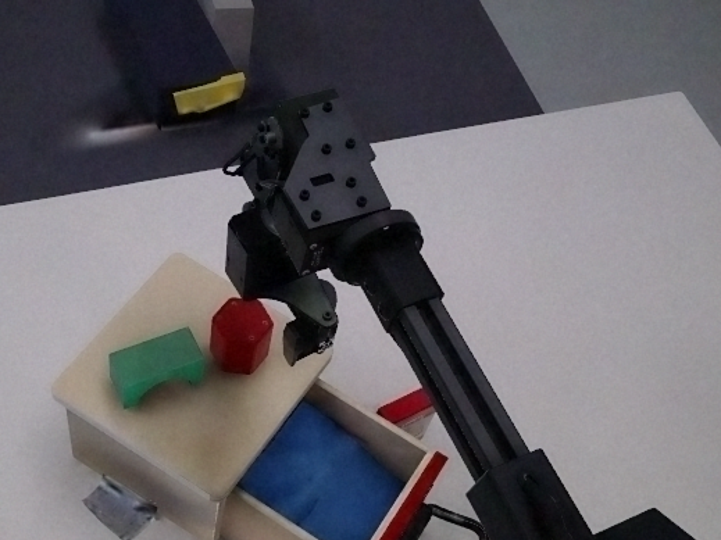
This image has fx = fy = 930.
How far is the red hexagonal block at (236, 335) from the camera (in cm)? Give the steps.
Actual size ~ 4.2 cm
Endpoints: (211, 332), (270, 339)
Size in pixels = sqrt((270 - 211)**2 + (339 - 332)**2) = 59 px
Distance = focal length * actual size / size in pixels = 930 * 4.2 / 59 = 66.2 cm
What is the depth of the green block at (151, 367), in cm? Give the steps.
Actual size ~ 6.5 cm
Endpoints: (112, 383), (199, 350)
Size in pixels = sqrt((199 - 112)**2 + (383 - 350)**2) = 93 px
Distance = focal length * actual size / size in pixels = 930 * 6.5 / 93 = 65.0 cm
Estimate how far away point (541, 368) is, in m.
0.83
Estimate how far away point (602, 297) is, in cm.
87.7
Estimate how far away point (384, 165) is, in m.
0.94
